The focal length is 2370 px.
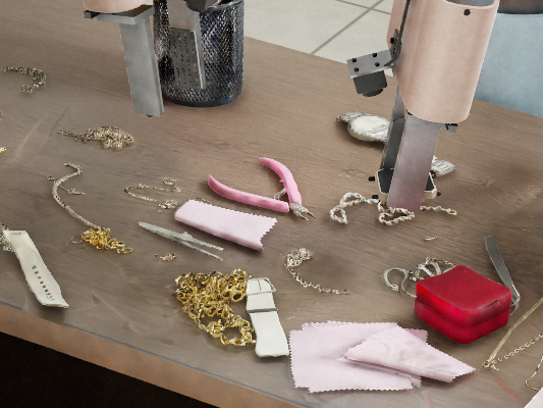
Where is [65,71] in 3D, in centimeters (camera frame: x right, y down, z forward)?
(-18.5, -11.9, 213.5)

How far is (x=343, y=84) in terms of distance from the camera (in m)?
2.14

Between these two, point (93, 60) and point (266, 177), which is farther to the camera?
point (93, 60)

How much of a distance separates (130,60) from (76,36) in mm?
360

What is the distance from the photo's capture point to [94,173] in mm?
1970

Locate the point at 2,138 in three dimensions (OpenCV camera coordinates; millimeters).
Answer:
(-229, -56, 2019)

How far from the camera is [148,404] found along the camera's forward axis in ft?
6.21

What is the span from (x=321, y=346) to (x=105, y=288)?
0.18 m

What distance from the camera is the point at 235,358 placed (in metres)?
1.73

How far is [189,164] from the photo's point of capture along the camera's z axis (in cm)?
199.1

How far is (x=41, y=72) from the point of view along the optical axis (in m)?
2.12

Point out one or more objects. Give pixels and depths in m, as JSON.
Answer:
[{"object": "pink cloths", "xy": [323, 356], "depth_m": 1.735}, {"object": "pink-handled pliers", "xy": [291, 186], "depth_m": 1.948}, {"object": "white watch strap", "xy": [42, 289], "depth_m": 1.802}, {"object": "red velvet box", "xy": [458, 304], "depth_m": 1.753}, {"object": "flat gold snake necklace", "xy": [507, 334], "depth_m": 1.775}, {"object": "short white band", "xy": [260, 317], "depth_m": 1.779}]

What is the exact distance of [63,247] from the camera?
1864 mm

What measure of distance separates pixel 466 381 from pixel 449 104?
20.1 centimetres

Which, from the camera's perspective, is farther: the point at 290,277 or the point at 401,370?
the point at 290,277

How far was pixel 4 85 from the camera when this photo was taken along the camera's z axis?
82.95 inches

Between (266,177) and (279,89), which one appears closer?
(266,177)

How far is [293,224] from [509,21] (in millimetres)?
329
